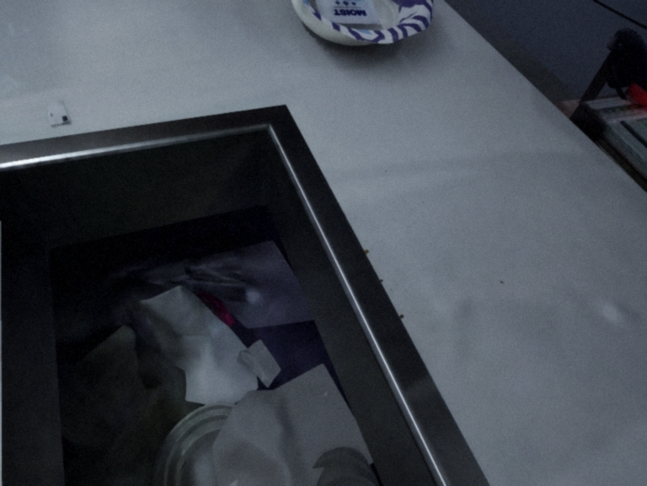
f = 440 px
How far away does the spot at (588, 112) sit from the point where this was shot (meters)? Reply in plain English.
The z-distance from the camera to the spot at (588, 112) is 0.46 m.
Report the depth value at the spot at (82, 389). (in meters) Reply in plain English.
The distance from the camera to the spot at (82, 389) comes out to 0.35 m.
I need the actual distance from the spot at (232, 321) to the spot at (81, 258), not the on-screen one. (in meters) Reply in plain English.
The 3D distance between the spot at (232, 321) and the spot at (81, 258) comes to 0.15 m.
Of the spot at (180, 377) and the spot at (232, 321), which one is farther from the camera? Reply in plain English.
In terms of distance to the camera, between the spot at (232, 321) and the spot at (180, 377) the larger belongs to the spot at (232, 321).
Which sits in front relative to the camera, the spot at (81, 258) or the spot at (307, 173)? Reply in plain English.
Between the spot at (81, 258) and the spot at (307, 173), the one closer to the camera is the spot at (307, 173).
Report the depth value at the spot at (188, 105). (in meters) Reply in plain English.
The spot at (188, 105) has a depth from the camera of 0.29 m.
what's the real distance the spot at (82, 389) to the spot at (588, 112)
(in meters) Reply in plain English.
The vector from the spot at (82, 389) to the spot at (588, 112) has a length of 0.54 m.
